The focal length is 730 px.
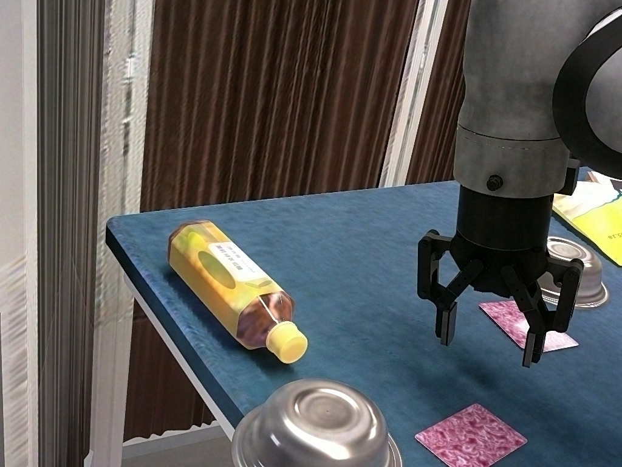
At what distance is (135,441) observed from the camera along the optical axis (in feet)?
4.529

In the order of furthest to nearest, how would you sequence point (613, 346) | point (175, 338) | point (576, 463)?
point (613, 346), point (175, 338), point (576, 463)

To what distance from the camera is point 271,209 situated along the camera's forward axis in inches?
38.03

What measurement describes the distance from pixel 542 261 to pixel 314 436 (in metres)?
0.236

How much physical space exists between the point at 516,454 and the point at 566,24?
0.343 metres

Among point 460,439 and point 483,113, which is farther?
point 460,439

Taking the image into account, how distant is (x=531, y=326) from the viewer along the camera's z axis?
61.9cm

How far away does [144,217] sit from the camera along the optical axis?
2.897 feet

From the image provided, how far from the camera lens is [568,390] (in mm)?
700

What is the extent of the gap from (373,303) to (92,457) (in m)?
0.791

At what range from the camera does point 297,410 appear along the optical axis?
1.786 feet

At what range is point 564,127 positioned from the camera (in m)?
0.452

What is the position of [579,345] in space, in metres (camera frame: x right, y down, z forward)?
(0.289, 0.120, 0.780)

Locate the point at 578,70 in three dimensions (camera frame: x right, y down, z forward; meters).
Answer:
(0.159, -0.097, 0.430)

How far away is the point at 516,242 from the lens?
57.5 centimetres

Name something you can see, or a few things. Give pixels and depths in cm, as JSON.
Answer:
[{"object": "yellow drink bottle", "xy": [209, 249], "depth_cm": 71.2}, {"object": "pink playing card", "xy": [494, 442], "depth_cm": 61.1}]

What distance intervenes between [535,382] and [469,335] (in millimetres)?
85

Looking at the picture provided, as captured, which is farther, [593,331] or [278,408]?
[593,331]
